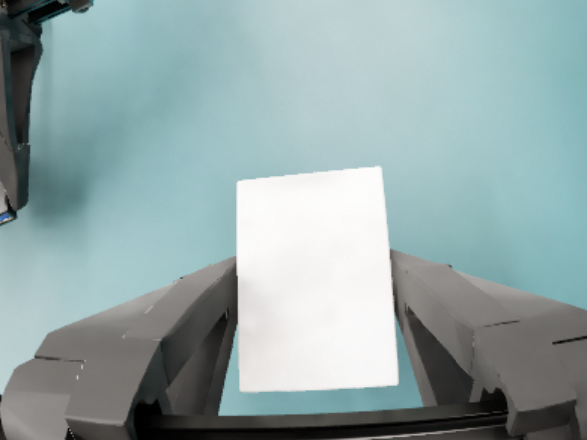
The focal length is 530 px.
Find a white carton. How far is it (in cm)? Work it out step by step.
Pixel: (292, 303)
Edges: (306, 173), (319, 390)
Size in pixels = √((319 - 306)² + (390 - 173)²) = 217 px
Physical size ≈ 6.4 cm
Depth = focal length · physical size / size in pixels = 530 · 6.4 / 217 = 15.6 cm
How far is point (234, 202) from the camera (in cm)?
24.9
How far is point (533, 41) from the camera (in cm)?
28.4
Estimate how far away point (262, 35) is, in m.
0.288
